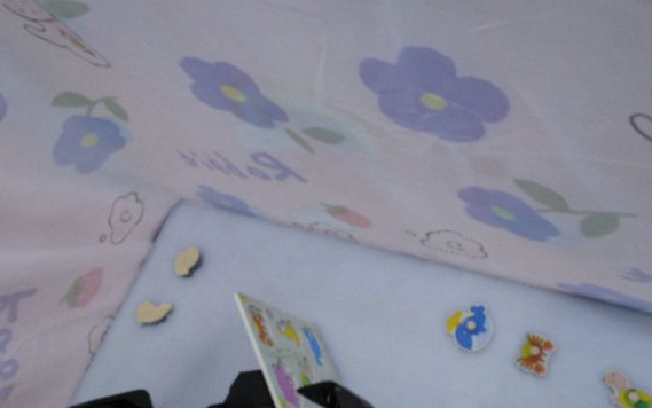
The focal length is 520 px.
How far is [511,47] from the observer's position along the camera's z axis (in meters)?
0.330

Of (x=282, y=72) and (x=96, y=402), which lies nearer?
(x=282, y=72)

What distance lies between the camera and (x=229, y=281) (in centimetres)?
92.8

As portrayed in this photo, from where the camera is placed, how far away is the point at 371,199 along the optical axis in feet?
2.209

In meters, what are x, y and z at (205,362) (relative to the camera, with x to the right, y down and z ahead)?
(-0.199, 0.263, 0.864)

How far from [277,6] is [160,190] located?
2.219ft

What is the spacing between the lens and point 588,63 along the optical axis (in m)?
0.316

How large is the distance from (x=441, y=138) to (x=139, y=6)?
0.285 meters

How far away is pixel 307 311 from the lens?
2.837 feet

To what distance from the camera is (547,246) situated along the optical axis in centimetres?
59.0

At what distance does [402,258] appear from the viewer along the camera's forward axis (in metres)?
0.870

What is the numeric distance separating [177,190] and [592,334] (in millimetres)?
742

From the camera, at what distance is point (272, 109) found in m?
0.533

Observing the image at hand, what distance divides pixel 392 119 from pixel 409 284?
1.443ft

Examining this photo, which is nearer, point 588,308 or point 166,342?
point 588,308

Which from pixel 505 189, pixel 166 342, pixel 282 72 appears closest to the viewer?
pixel 282 72

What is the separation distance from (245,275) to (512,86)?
2.162ft

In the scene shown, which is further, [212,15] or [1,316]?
[1,316]

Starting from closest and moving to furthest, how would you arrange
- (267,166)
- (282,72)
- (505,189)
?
1. (282,72)
2. (505,189)
3. (267,166)

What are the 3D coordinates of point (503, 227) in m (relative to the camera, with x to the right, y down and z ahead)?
(0.200, 0.026, 0.593)

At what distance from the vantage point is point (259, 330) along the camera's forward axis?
659 mm

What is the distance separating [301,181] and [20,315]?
1.510ft

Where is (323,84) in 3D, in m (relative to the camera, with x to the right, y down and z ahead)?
(-0.002, -0.103, 0.453)
